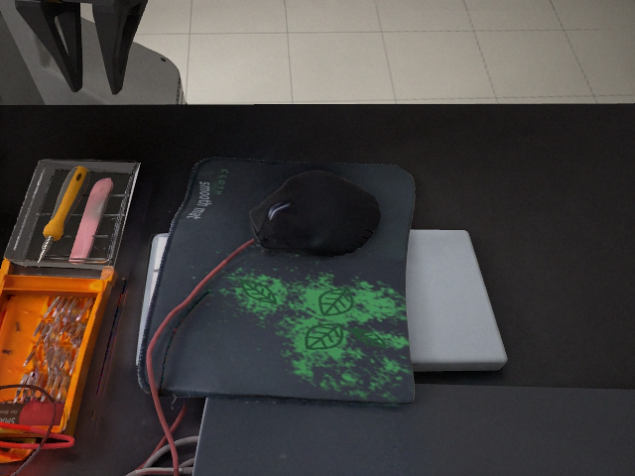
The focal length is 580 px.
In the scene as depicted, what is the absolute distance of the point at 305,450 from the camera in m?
0.37

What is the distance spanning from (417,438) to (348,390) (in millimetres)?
59

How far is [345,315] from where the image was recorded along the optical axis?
1.477 ft

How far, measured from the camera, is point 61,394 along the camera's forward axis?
427 millimetres

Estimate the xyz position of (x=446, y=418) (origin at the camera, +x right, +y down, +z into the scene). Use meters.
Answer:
(0.090, 0.125, 0.401)

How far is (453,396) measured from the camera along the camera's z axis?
425 millimetres

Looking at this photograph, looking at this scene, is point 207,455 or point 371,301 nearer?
point 207,455

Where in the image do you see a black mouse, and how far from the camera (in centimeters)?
(324, 229), 47.2 centimeters

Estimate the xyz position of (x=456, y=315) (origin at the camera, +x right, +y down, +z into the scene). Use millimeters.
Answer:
(113, 63, 472)

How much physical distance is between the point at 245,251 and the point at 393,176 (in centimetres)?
17.2

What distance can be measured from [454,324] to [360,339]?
83 millimetres

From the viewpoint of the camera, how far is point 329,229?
1.555 ft

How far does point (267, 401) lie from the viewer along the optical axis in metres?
0.41

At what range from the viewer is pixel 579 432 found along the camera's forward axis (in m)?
0.40

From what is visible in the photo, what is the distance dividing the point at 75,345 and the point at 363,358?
0.23 m

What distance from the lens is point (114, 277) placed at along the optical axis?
487 millimetres

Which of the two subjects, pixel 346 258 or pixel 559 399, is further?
pixel 346 258

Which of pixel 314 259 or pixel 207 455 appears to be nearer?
pixel 207 455
